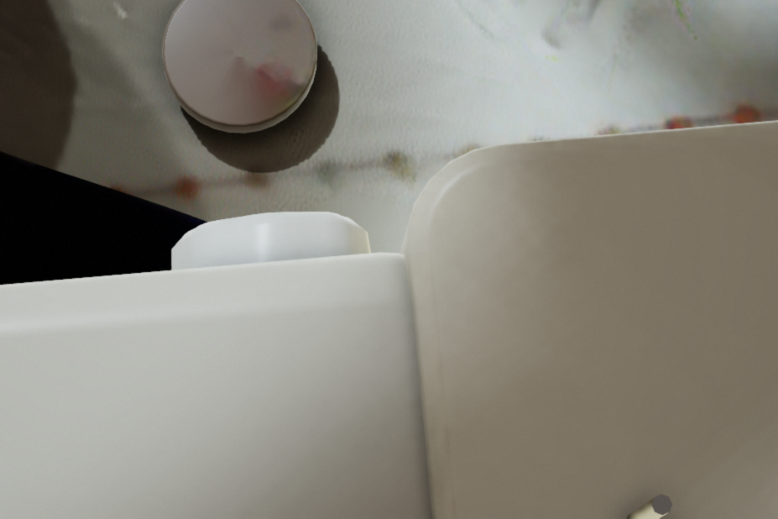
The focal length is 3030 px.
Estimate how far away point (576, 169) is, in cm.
63.2
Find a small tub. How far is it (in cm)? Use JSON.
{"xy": [229, 75], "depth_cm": 91.6}
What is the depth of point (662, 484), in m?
0.620
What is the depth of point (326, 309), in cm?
62.8
